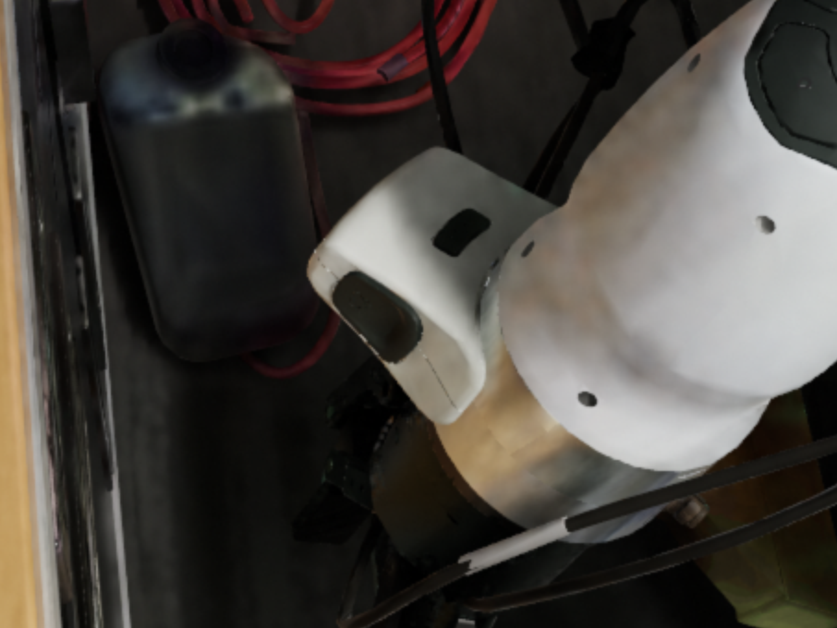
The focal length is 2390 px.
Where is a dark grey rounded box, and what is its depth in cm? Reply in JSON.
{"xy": [233, 148], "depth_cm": 190.2}
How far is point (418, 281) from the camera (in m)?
0.695
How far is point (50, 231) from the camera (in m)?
1.081
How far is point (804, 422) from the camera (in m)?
0.771
